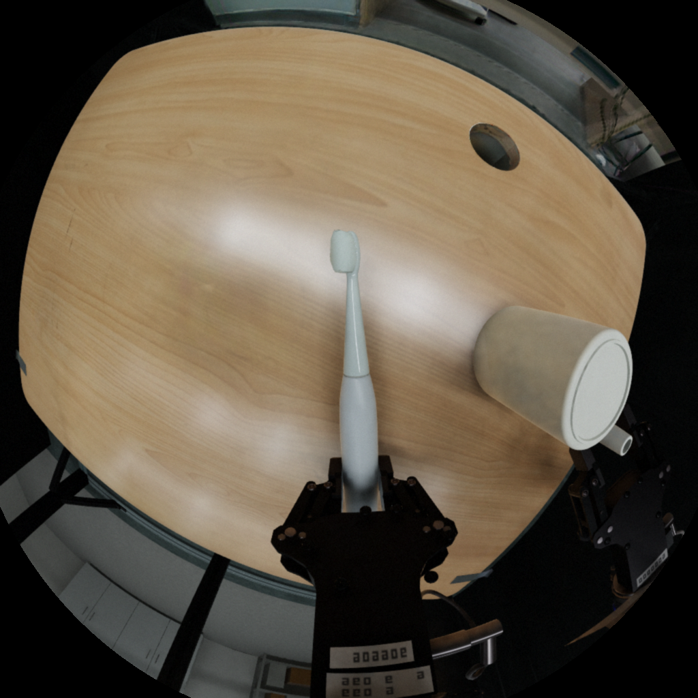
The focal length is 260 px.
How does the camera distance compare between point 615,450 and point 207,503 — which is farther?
point 207,503

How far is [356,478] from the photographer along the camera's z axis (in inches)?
5.99

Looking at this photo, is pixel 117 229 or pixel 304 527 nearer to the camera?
pixel 304 527

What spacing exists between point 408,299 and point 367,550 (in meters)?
0.151

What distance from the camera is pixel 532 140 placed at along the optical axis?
145mm

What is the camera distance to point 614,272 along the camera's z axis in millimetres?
166

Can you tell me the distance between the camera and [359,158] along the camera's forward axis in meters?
0.155

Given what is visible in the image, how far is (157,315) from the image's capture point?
0.175 m

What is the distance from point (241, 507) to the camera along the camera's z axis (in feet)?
0.687

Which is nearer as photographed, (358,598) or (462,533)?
(358,598)

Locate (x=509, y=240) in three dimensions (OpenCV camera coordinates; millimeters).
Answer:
(123, -83, 165)

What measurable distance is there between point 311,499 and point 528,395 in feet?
0.448

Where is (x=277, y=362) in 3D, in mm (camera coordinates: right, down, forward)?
(-50, 9, 182)

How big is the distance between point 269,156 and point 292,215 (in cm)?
5.5

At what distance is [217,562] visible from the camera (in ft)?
1.353

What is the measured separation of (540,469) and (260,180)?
36.6 cm

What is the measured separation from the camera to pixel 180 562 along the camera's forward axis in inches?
40.77
